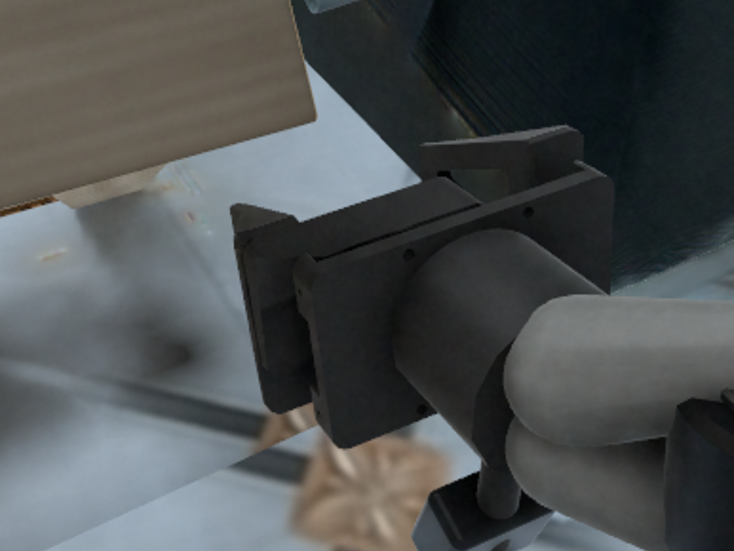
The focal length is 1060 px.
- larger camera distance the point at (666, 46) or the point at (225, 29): The point at (666, 46)
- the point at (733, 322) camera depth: 0.24 meters
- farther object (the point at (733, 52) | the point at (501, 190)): The point at (501, 190)
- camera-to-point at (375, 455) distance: 0.54 meters
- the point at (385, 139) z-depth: 0.78 meters
